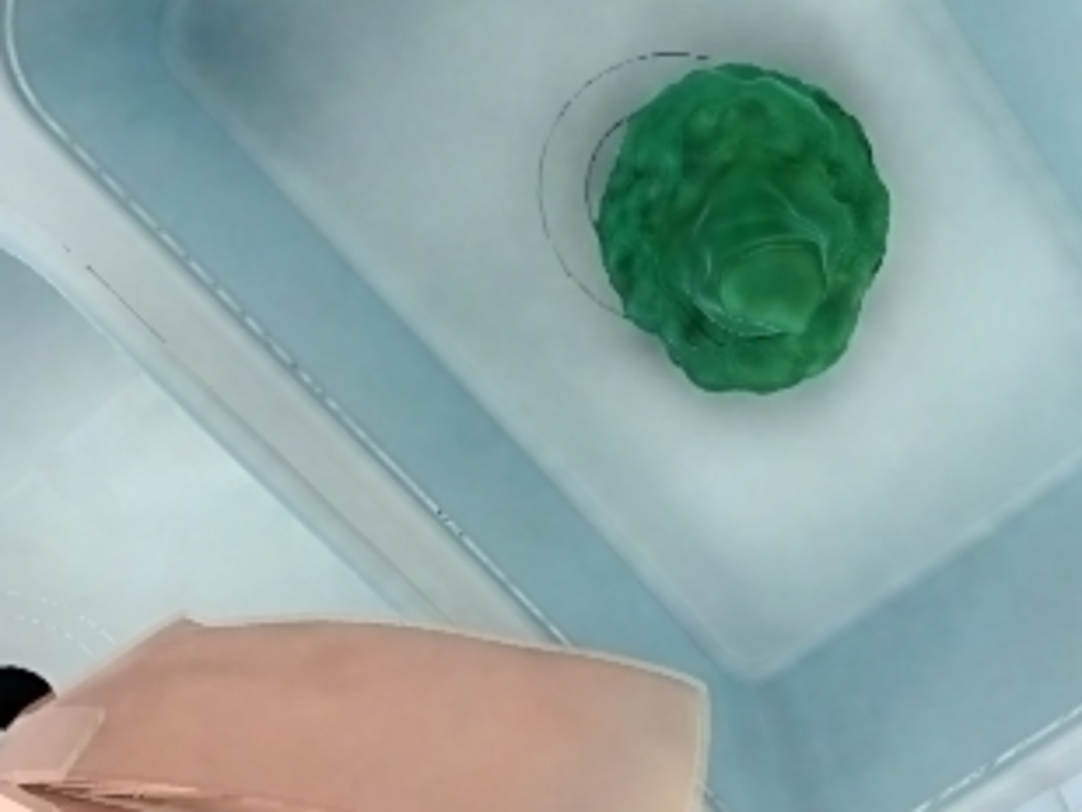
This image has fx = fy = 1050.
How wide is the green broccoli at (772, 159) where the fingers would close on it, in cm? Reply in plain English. The physical width of the green broccoli at (772, 159) comes out to 4.7 cm.
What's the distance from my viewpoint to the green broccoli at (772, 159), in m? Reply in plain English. The green broccoli at (772, 159) appears at a camera distance of 0.164 m.
